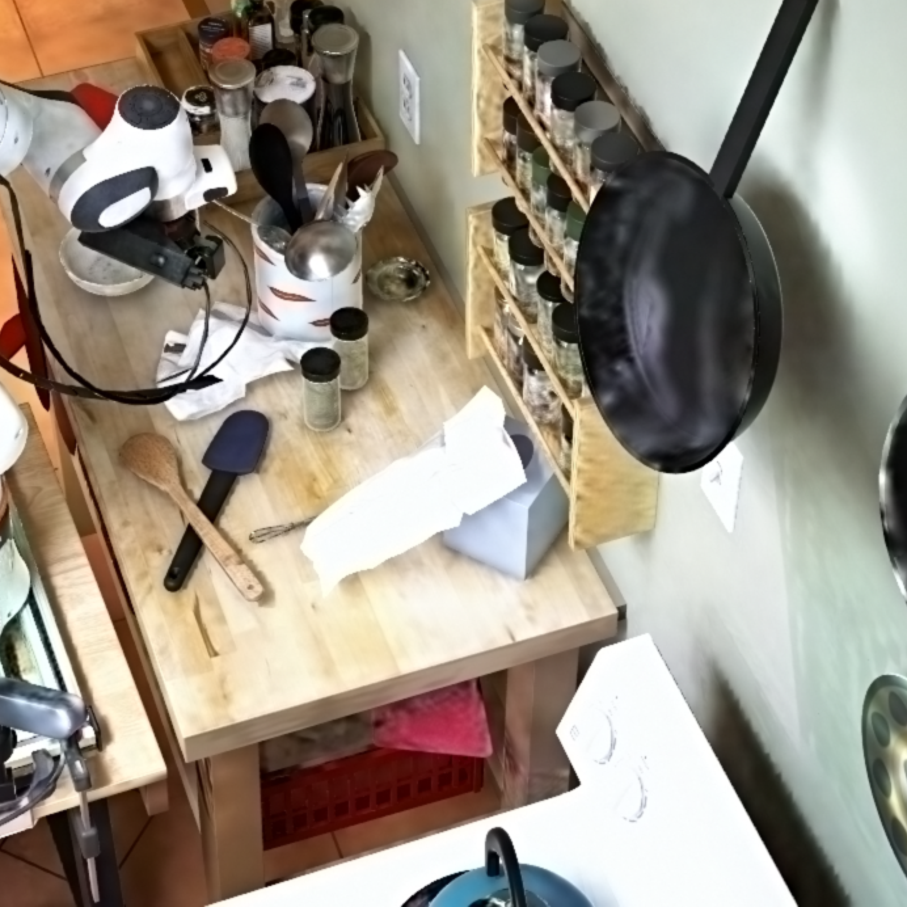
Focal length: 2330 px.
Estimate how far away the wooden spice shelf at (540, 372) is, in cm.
259.4
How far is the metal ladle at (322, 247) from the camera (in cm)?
288.0
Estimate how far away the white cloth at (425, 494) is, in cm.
272.3
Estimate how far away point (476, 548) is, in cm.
275.9
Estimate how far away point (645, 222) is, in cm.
208.9
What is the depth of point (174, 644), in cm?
269.5
